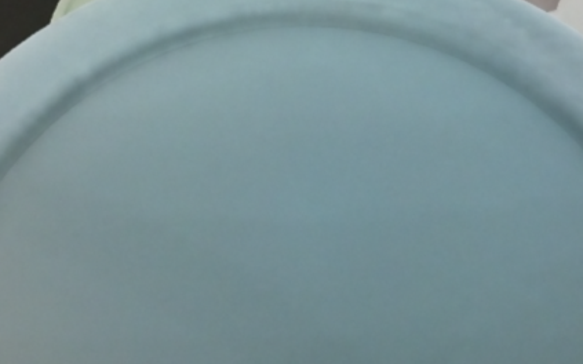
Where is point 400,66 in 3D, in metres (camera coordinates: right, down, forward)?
(0.006, -0.007, 0.064)

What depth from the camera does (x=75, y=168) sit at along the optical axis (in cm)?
6.3

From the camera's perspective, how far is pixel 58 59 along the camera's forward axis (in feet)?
0.213

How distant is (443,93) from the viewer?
0.064 meters

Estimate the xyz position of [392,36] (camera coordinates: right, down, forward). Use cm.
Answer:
(0.6, -0.9, 6.5)

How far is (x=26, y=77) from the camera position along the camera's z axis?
6.5 cm

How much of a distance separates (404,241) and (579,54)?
1.6 centimetres

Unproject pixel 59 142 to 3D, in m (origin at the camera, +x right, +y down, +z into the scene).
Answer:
(-0.013, -0.002, 0.063)

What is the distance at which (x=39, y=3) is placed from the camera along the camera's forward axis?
45.3 centimetres

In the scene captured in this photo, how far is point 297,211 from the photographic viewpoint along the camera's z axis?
6.1 centimetres

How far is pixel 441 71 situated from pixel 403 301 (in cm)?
1.4

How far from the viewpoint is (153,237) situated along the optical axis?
0.061 m

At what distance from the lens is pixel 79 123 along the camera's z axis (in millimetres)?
64

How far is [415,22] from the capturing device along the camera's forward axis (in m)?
0.064

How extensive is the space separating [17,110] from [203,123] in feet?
0.035
